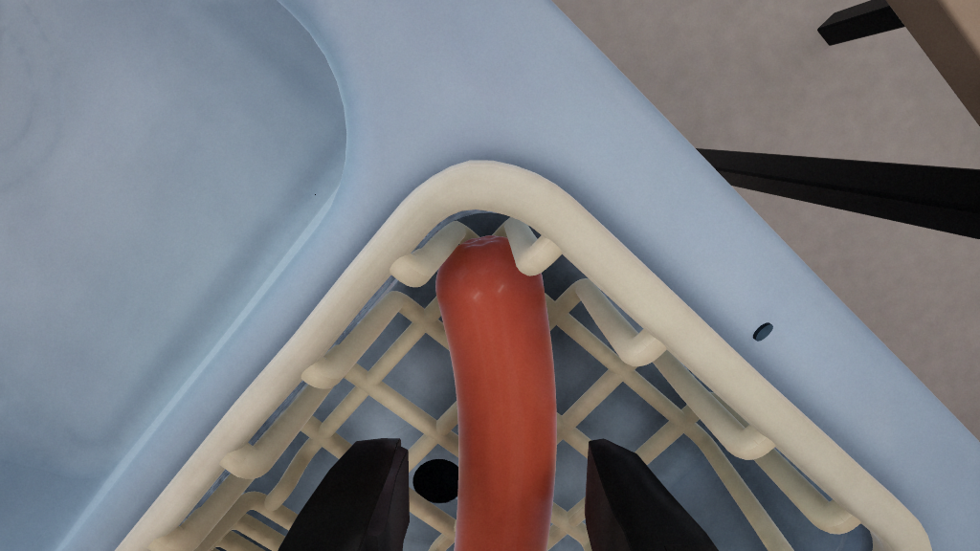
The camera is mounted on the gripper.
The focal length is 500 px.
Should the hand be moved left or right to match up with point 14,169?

left

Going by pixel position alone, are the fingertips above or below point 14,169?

below

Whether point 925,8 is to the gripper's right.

yes

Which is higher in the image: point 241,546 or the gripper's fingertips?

the gripper's fingertips

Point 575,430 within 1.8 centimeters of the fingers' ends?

no

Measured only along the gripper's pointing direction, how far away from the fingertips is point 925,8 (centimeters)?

about 9.0 centimeters

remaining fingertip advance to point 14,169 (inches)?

about 1.0 inches

